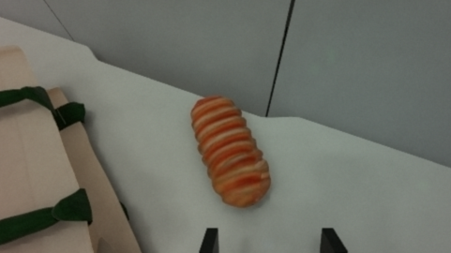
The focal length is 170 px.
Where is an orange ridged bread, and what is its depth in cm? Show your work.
Position in the image: (239, 156)
Edge pixels: (202, 161), (255, 140)
Apparent size = sqrt((255 - 202)**2 + (161 - 140)**2) = 57 px
Actual size ~ 6.4 cm
Depth = focal length * actual size / apparent size = 170 * 6.4 / 57 = 19.1 cm
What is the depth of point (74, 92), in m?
0.263
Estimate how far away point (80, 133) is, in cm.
21.1
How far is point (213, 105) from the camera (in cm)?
22.3
